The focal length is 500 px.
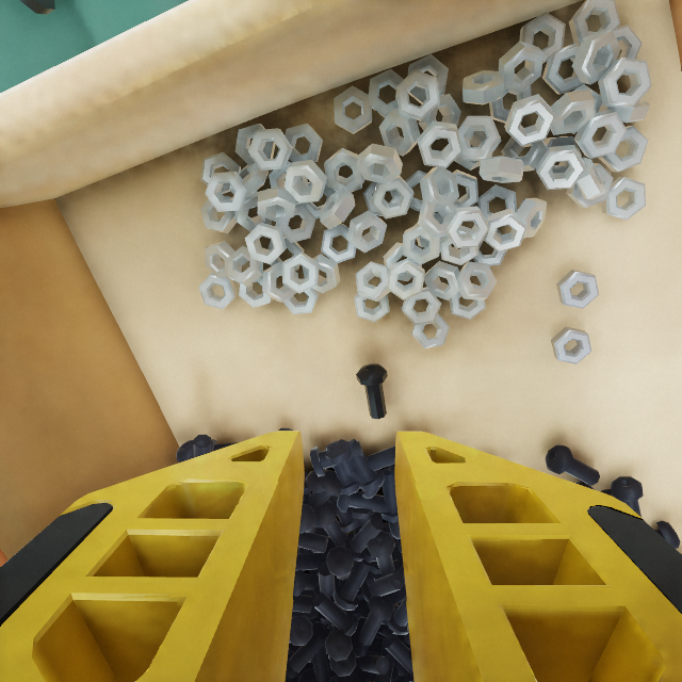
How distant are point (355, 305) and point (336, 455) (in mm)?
35

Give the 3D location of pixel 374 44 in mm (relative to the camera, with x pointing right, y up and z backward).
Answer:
(5, 42, -72)

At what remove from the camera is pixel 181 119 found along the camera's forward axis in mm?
73

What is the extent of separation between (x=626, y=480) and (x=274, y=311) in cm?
8.8

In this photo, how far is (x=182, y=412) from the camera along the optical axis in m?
0.120

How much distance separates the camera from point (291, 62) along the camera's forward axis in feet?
0.214

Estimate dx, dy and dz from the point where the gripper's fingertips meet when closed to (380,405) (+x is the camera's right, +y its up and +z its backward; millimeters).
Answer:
(8, 6, -18)

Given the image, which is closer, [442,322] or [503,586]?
[503,586]

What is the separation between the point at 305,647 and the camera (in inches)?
4.98

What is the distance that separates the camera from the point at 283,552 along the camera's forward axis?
0.248ft

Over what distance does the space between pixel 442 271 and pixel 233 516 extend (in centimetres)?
6.1

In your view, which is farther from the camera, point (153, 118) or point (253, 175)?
point (253, 175)

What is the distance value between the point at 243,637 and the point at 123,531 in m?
0.018

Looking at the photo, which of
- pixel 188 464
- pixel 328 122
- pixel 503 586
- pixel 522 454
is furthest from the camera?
pixel 522 454

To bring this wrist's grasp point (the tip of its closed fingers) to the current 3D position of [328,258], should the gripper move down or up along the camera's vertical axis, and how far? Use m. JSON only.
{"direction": "up", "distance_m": 0.038}

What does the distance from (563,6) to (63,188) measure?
3.76 inches

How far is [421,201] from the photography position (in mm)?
97

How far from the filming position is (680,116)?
0.092 metres

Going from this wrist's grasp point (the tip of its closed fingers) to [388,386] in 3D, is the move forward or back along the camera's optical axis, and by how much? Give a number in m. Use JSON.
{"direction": "forward", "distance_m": 0.021}

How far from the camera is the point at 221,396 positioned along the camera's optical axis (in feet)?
0.387

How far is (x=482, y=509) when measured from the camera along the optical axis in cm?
7.1

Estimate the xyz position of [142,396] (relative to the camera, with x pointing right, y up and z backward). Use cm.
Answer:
(-4.5, -1.3, -11.5)

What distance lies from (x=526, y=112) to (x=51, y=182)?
80mm

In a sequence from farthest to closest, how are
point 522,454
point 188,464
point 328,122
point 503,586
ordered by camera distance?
1. point 522,454
2. point 328,122
3. point 188,464
4. point 503,586

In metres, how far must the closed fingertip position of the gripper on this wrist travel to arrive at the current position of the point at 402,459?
0.014

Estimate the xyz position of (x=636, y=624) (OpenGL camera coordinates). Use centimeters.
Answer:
(2.6, -2.4, -4.3)
